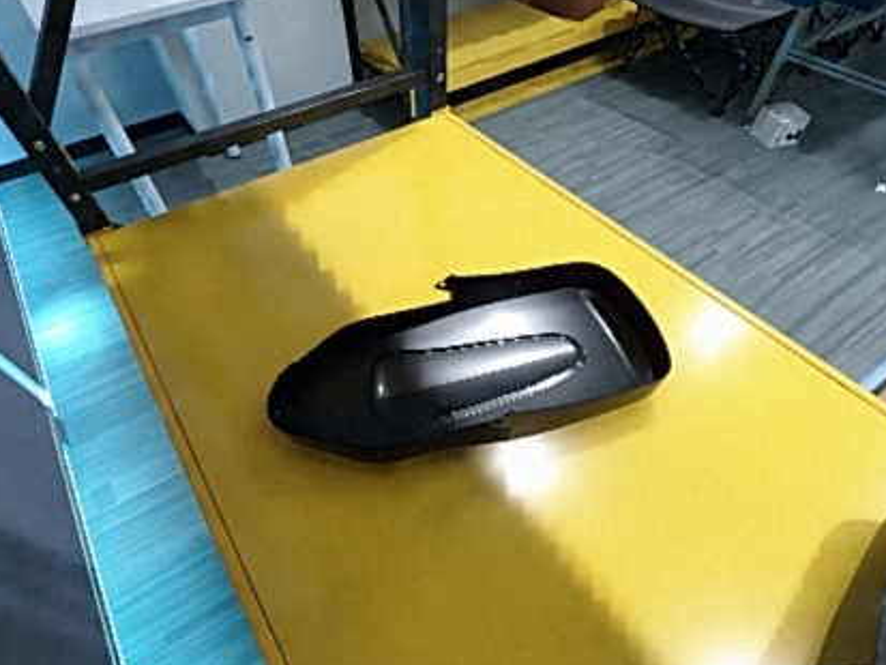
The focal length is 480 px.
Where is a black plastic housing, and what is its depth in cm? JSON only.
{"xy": [578, 314], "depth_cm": 44.0}
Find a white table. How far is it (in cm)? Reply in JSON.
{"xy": [161, 1], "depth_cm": 105.2}
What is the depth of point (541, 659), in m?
0.291
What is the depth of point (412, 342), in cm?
42.5
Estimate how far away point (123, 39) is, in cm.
108.1
